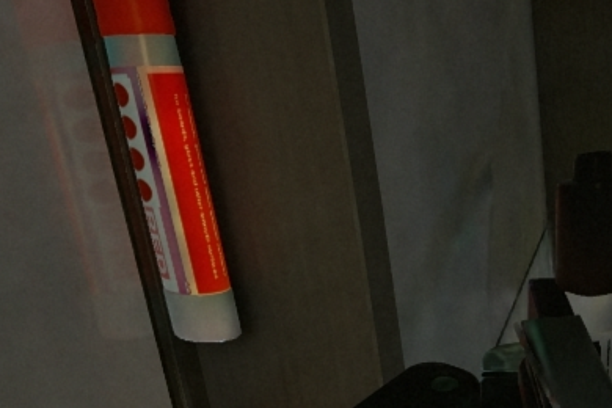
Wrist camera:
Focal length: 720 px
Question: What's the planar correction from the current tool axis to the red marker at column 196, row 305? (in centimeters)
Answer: left: 11.0 centimeters and down: 2.4 centimeters

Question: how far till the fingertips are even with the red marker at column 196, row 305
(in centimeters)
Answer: 5.4 centimeters

